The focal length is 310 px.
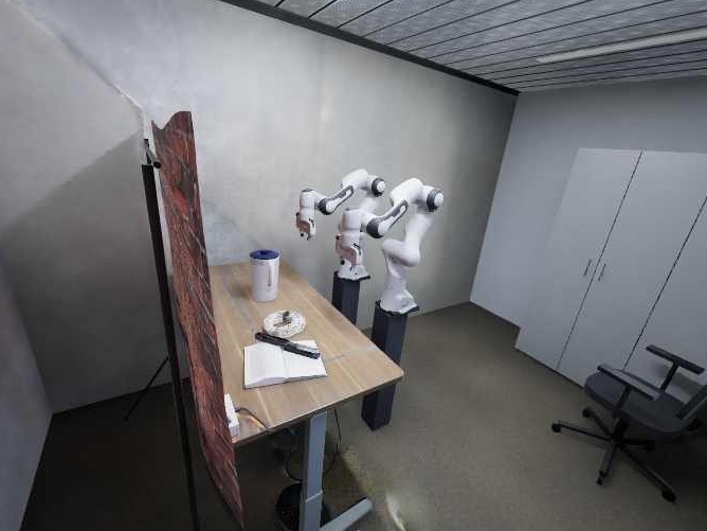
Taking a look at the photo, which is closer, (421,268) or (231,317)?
(231,317)

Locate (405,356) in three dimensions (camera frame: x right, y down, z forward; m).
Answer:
(0.484, 0.833, 2.808)

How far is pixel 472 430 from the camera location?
6.873ft

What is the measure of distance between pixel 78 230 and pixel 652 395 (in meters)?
3.159

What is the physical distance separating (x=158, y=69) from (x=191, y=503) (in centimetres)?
203.5

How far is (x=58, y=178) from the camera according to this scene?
162.1 cm

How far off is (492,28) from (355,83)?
0.936 meters

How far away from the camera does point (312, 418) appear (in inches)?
43.08

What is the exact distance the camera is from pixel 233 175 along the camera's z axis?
6.723ft

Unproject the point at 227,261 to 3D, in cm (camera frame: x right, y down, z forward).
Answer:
(-89.6, -2.9, 221.3)

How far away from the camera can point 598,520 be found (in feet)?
5.295

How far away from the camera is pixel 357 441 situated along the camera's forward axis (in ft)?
6.388

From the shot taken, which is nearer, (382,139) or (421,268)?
(382,139)

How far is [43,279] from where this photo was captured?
1.723 meters

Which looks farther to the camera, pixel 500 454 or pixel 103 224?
pixel 500 454

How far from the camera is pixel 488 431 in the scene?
2097mm

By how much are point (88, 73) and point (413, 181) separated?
1.692m

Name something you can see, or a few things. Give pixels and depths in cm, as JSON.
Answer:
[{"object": "pitcher", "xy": [263, 268], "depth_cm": 165.6}, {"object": "black stapler", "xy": [290, 347], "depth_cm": 131.0}, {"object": "open book", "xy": [264, 369], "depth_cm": 118.1}, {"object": "coiled cable", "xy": [268, 328], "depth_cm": 144.4}]
